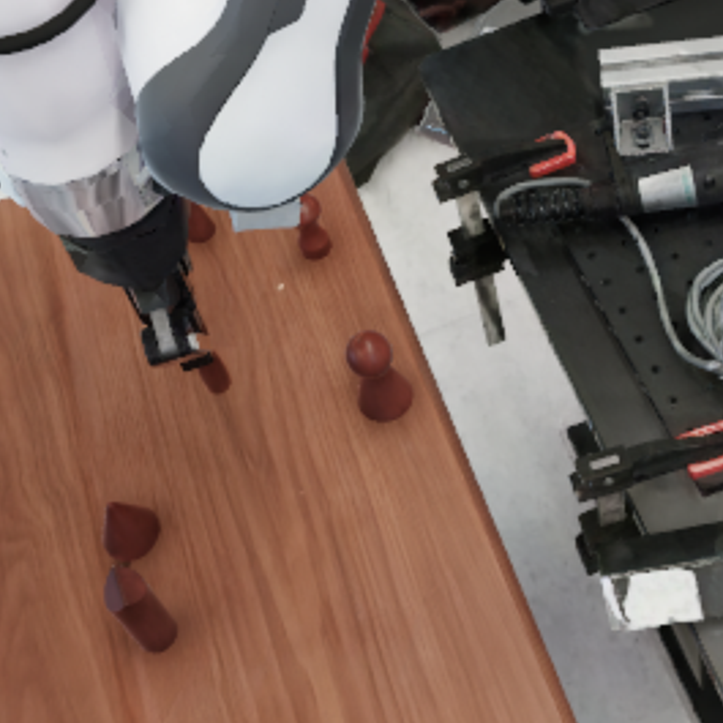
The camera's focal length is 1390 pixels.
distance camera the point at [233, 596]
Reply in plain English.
I'd estimate 91.1 cm.
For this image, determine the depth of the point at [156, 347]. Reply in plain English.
78.7 cm, roughly.
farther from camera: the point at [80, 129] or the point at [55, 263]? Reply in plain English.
I'd go with the point at [55, 263].
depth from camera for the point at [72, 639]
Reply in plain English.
The point at [72, 639] sits about 91.7 cm away.
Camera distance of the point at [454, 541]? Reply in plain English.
Depth: 90.0 cm.
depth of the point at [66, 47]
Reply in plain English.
Looks like 62.3 cm.
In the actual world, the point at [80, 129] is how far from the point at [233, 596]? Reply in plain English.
Somewhere around 36.2 cm.
